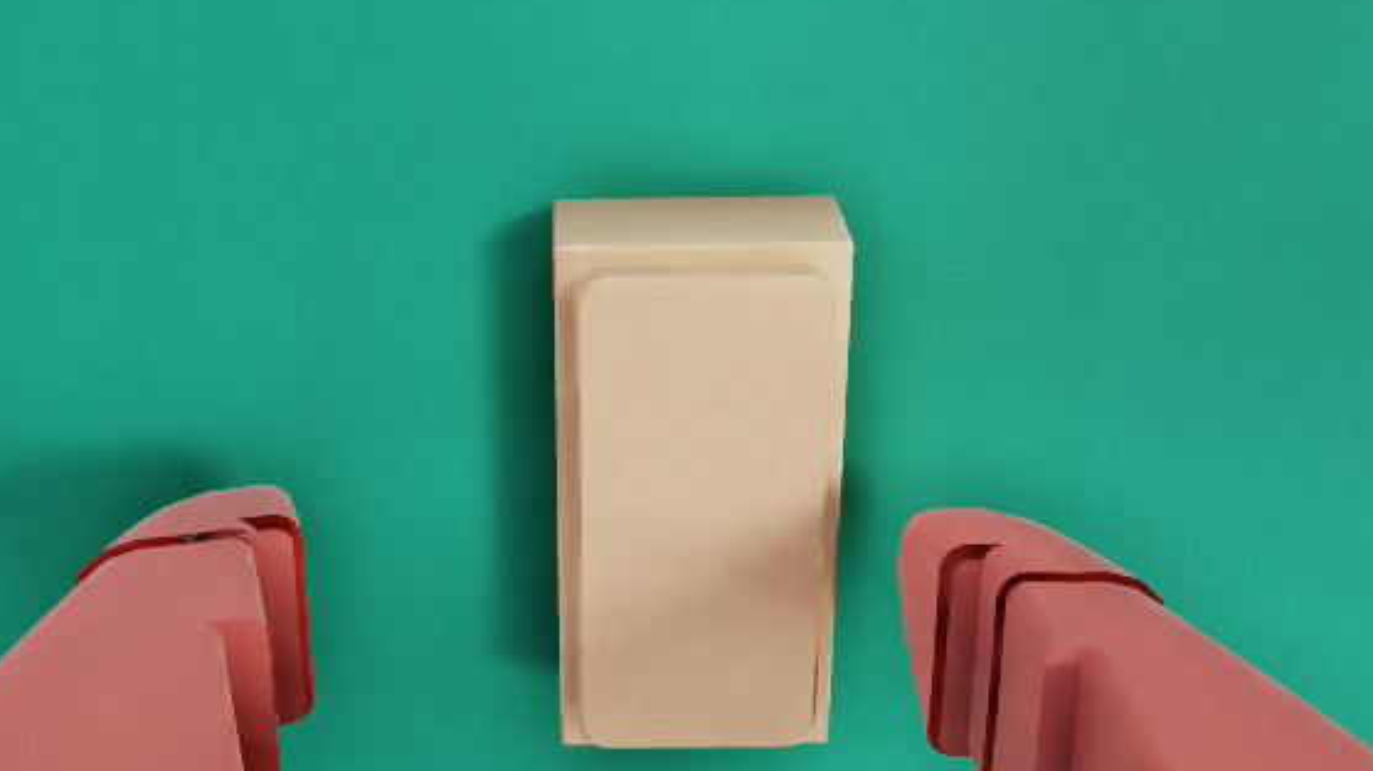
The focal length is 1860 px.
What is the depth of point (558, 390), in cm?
10.1
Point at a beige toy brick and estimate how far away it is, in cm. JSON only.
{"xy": [750, 331], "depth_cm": 9.7}
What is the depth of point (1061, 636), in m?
0.082
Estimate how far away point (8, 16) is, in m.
0.101
